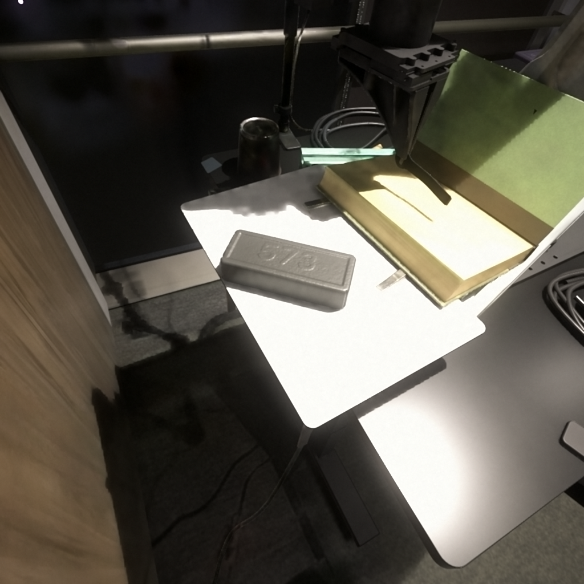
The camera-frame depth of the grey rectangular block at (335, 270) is 351 millimeters.
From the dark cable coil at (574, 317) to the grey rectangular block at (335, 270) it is 304 millimeters.
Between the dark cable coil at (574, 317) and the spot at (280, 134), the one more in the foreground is the dark cable coil at (574, 317).
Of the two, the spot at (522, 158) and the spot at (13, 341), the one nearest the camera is the spot at (522, 158).
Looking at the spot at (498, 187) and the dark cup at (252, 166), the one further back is the dark cup at (252, 166).
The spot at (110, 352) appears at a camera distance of 1302 millimeters.
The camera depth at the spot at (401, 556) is 1083 millimeters.
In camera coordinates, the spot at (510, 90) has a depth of 410 millimeters.
